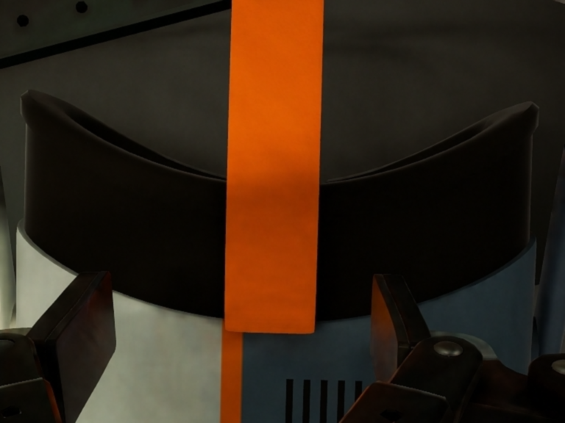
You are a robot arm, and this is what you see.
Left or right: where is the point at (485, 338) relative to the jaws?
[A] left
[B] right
[B] right
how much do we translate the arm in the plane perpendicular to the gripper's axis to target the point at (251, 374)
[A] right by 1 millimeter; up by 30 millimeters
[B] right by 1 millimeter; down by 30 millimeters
[B] right by 1 millimeter; down by 30 millimeters
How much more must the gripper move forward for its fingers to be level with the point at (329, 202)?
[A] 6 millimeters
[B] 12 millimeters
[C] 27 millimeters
[C] 27 millimeters
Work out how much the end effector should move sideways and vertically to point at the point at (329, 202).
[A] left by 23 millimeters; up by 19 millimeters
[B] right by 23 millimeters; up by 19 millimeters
[B] right by 23 millimeters; up by 19 millimeters
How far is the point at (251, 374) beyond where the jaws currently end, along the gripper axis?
15 millimeters
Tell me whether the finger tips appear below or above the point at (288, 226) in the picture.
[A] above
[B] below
[B] below
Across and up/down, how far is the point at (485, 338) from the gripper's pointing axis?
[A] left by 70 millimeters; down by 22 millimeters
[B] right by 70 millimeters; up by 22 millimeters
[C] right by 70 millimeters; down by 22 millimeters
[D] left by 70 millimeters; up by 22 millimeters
[C] right by 70 millimeters; down by 22 millimeters
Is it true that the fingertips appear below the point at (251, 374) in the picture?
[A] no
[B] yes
[A] no
